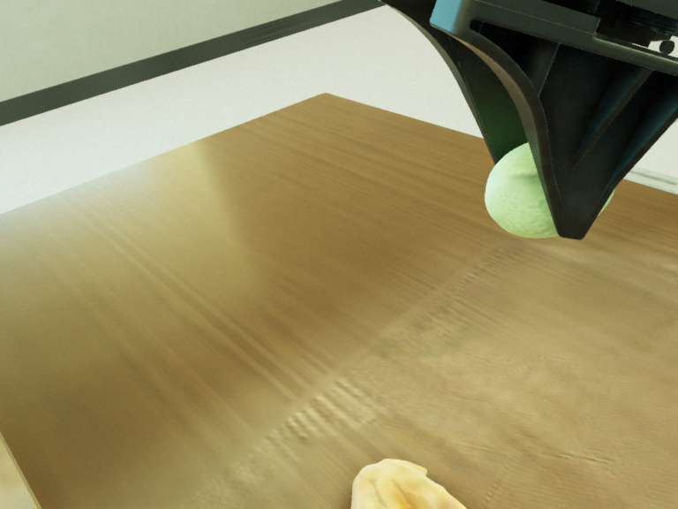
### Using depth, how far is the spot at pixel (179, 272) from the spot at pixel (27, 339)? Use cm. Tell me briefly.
9.1 cm or so.

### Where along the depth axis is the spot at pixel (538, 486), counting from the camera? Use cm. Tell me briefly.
25.5 cm from the camera.

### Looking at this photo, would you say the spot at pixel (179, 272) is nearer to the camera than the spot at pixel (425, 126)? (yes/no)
Yes

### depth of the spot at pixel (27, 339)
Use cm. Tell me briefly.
Maybe 37.7 cm.

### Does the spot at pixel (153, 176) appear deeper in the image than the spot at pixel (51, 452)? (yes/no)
Yes

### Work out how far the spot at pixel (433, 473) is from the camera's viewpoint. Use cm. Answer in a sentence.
Its depth is about 26.6 cm.

